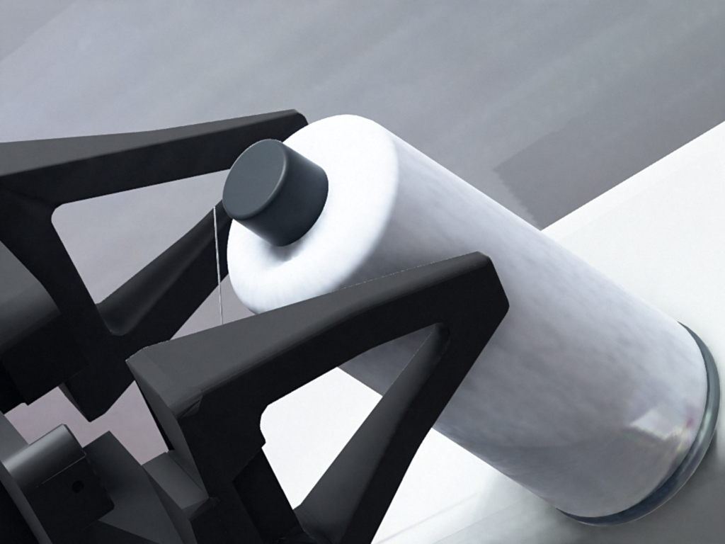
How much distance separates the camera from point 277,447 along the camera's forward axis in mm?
700

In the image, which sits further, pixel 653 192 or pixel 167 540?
pixel 653 192

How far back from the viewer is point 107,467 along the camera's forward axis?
1.813 feet

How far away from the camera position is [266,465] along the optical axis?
0.507 m

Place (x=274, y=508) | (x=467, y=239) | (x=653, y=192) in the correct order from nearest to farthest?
(x=274, y=508) → (x=467, y=239) → (x=653, y=192)

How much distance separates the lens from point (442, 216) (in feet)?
1.782

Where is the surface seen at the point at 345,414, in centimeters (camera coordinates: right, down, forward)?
(-0.4, 3.6, 68.7)

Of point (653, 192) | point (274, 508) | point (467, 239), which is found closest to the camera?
point (274, 508)

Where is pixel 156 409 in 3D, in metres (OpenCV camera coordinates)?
(-0.038, 0.025, 0.496)

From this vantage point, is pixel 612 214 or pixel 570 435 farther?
pixel 612 214

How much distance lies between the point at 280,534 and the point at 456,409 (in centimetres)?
6.5

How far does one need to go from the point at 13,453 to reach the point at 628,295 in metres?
0.161

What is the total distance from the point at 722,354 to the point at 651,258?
3.8 centimetres

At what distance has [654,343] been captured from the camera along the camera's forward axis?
58.6 centimetres

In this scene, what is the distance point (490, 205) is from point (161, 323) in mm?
83

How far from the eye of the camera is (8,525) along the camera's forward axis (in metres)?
0.515

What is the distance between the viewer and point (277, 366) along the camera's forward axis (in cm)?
49.6

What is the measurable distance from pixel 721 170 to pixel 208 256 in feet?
0.404

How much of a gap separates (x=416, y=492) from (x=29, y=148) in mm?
140

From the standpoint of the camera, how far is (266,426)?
0.707m

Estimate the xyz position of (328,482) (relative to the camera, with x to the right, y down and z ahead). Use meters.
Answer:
(-0.007, 0.041, 0.527)

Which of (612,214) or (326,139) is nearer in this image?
(326,139)

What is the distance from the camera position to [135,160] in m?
0.576
